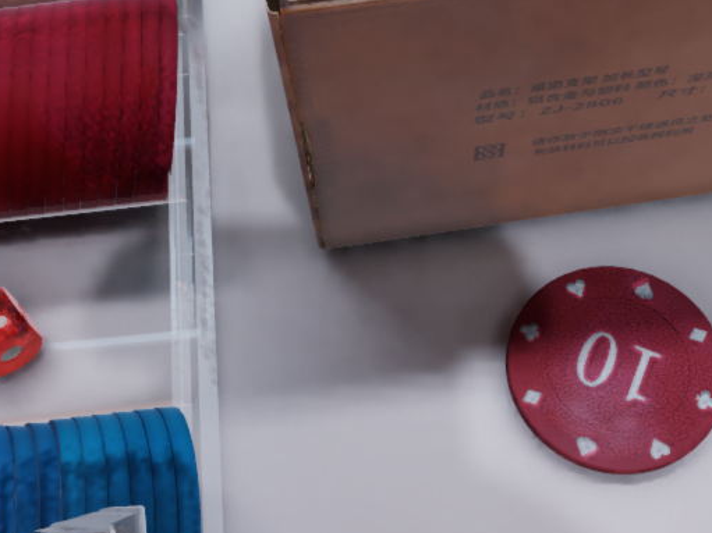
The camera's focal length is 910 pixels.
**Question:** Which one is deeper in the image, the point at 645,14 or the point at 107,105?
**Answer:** point at 107,105

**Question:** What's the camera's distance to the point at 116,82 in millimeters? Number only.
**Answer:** 152

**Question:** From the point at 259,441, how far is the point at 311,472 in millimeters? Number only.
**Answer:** 11

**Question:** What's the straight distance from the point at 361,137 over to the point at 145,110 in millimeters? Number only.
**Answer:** 37

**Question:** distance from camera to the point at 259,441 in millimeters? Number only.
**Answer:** 163

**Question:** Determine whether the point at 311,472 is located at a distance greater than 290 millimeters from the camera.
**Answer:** no

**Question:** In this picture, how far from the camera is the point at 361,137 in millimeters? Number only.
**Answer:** 145

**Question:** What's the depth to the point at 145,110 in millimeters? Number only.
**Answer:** 152

